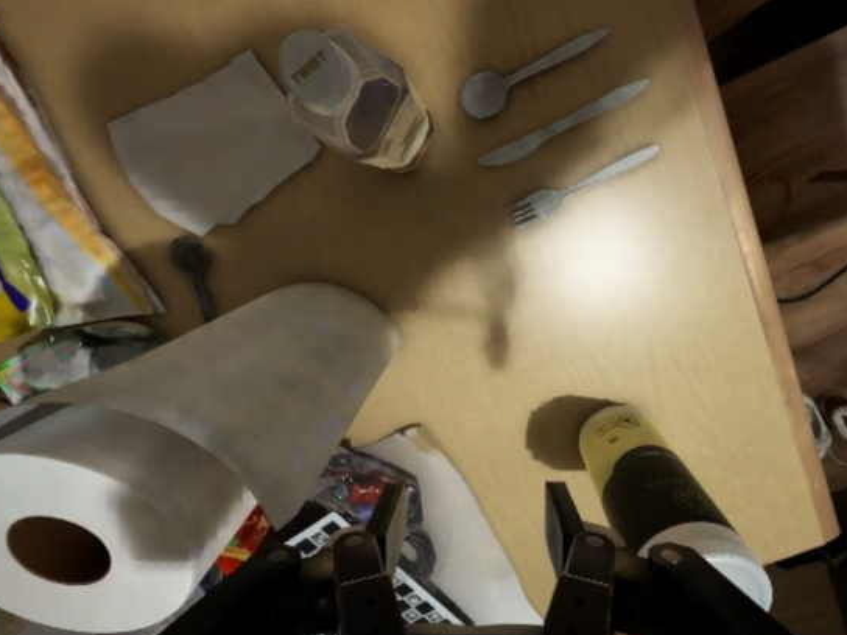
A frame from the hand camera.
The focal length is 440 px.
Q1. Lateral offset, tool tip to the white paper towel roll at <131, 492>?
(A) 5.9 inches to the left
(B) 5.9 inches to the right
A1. (A)

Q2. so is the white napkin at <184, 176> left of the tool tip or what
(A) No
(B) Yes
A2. (B)

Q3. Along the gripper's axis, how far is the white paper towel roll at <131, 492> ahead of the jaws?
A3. 0.8 inches

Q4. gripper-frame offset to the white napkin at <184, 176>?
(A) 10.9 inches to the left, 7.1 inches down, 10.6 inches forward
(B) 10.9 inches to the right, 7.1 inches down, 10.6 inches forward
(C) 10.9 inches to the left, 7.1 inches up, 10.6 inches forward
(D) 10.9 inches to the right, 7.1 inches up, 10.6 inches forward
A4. (C)

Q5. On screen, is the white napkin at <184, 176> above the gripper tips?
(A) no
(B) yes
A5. (B)

